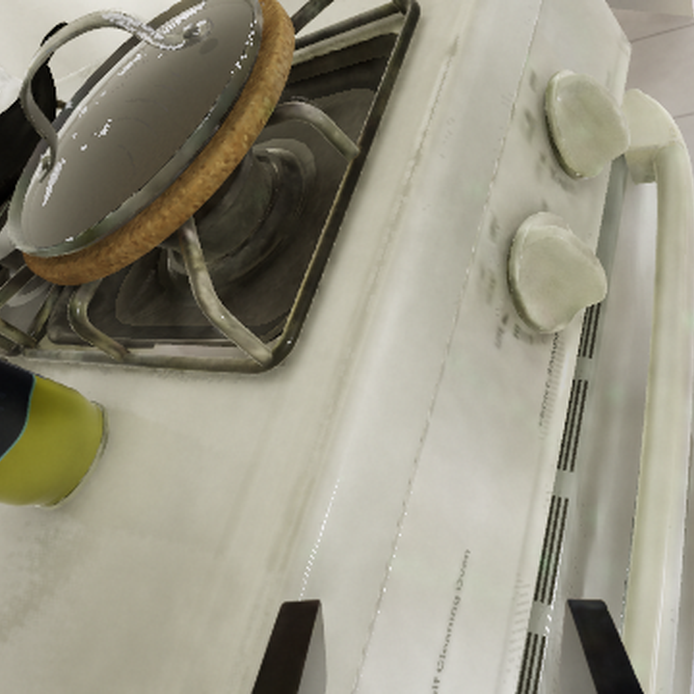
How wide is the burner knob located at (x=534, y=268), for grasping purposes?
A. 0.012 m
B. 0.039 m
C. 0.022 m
B
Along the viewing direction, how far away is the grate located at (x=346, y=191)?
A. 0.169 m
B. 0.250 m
B
